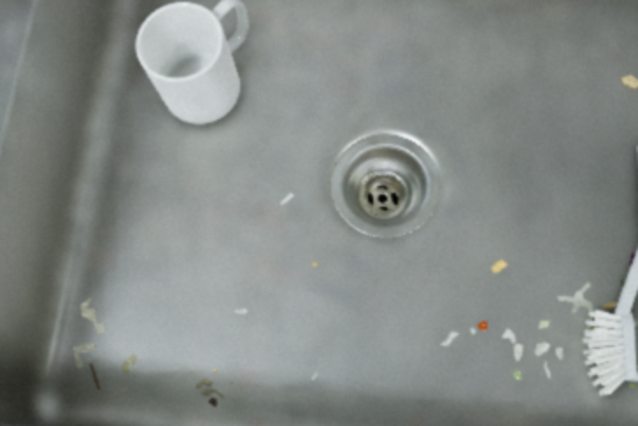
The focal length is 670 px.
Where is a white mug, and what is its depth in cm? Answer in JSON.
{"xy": [167, 37], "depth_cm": 67.9}
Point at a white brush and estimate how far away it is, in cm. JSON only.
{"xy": [616, 369], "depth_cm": 59.9}
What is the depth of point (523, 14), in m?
0.721
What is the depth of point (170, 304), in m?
0.663
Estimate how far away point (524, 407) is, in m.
0.609
